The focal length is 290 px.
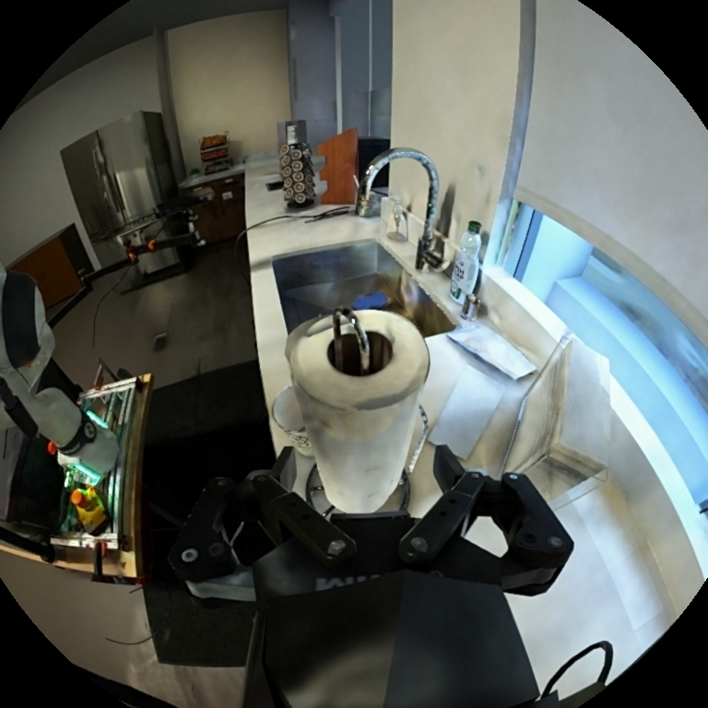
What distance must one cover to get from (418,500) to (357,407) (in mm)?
334

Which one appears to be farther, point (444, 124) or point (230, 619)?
point (230, 619)

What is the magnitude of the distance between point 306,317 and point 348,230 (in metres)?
0.415

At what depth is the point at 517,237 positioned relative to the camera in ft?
2.094

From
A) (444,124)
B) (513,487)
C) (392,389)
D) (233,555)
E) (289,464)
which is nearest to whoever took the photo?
(233,555)

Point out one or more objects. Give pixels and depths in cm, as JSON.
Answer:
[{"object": "clear napkin holder", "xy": [563, 480], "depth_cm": 27.7}, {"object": "chrome tap spout", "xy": [361, 202], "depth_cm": 63.3}, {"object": "black wire paper towel holder", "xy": [348, 312], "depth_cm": 16.5}, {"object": "flat white packet", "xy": [485, 338], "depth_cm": 62.0}]

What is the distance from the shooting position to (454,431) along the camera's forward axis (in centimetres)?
48.8

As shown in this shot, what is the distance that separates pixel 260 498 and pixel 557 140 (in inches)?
28.66

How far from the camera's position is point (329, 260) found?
1.056 metres

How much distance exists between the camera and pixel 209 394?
1.589m

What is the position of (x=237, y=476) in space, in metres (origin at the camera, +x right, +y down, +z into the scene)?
(-0.573, 0.600, 1.252)

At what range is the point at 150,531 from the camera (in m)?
0.501

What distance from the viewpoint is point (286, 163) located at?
1138 millimetres

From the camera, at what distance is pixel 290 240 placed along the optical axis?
1042 millimetres

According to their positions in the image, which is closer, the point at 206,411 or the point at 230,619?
the point at 230,619

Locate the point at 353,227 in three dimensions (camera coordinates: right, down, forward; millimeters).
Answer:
(-2, -526, 1119)

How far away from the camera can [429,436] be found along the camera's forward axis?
0.483 metres

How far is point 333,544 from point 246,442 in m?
1.474
